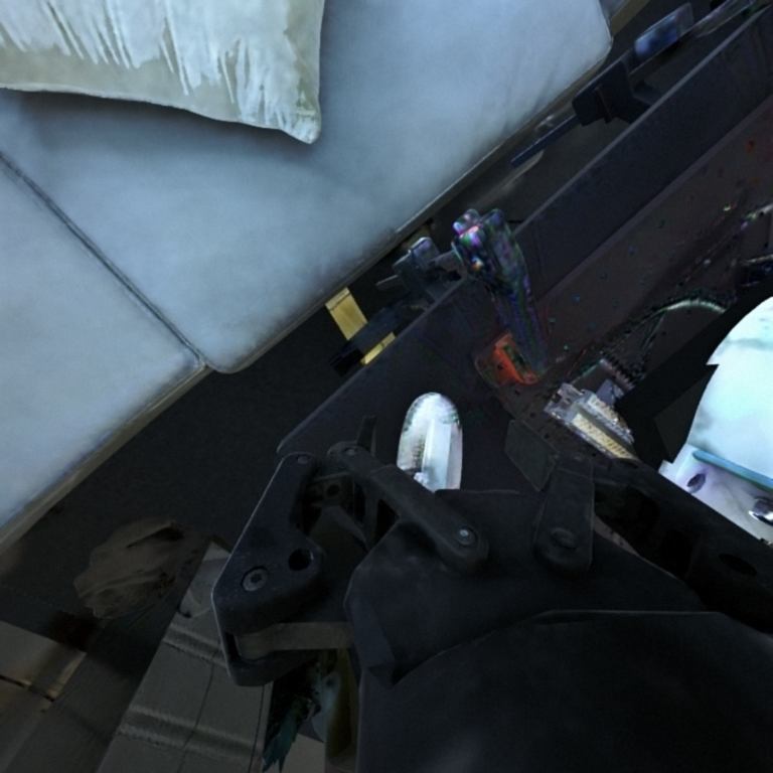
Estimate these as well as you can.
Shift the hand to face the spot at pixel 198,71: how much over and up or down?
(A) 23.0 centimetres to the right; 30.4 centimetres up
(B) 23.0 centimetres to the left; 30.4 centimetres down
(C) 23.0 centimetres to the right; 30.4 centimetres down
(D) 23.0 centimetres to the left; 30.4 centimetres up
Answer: D
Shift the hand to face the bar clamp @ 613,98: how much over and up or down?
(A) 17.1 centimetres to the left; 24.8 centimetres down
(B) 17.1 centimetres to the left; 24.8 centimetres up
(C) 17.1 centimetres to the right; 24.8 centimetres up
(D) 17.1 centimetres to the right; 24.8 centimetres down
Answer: C
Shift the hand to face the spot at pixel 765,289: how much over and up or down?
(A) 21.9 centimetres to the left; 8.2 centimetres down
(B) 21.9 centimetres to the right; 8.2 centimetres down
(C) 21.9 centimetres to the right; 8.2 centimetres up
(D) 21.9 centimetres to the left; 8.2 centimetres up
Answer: C
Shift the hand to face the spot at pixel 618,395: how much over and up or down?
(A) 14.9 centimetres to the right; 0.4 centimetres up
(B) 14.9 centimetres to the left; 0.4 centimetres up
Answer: A
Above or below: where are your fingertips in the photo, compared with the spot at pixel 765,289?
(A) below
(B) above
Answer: A
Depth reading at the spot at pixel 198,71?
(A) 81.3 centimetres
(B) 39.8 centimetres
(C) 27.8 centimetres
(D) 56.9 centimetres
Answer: C
